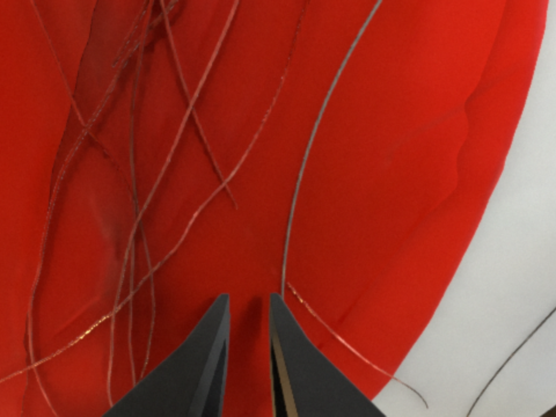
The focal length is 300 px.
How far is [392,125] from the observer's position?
99 millimetres

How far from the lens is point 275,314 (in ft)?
0.295

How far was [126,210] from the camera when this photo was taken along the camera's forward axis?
108 millimetres

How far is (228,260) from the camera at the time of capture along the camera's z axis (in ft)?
0.394

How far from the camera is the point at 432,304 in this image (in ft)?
0.458

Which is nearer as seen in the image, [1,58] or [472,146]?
[1,58]

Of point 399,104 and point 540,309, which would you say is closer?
point 399,104

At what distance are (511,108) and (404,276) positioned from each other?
0.241ft

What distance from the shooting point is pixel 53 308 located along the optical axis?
5.00 inches

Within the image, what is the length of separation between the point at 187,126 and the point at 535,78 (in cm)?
11.5

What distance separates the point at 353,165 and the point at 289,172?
0.023m

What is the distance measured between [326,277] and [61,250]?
10.3cm

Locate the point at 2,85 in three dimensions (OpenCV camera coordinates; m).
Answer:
(-0.078, -0.035, 0.086)

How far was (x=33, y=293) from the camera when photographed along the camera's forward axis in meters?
0.117

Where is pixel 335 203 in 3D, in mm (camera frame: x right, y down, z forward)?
(21, -2, 111)

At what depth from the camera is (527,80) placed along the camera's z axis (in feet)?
0.318

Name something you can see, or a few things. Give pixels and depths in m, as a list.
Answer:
- red petal [402,175]: 0.107 m

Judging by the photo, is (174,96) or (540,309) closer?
(174,96)
